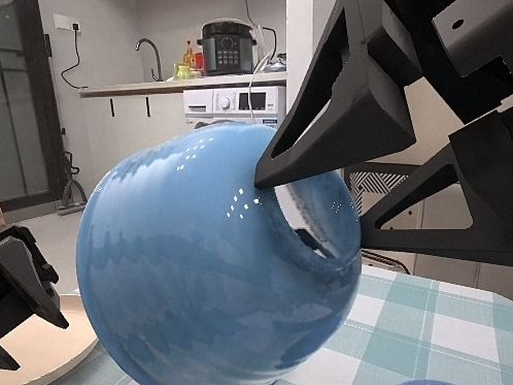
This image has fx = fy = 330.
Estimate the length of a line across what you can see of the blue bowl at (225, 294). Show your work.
Real span ≈ 13.4 cm
Edge pixels: (138, 151), (300, 365)
Span in the image = √((300 − 138)² + (365 − 151)²) = 268 px
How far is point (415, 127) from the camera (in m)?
1.773
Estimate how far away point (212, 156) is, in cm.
15.1
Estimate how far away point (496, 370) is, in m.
0.405
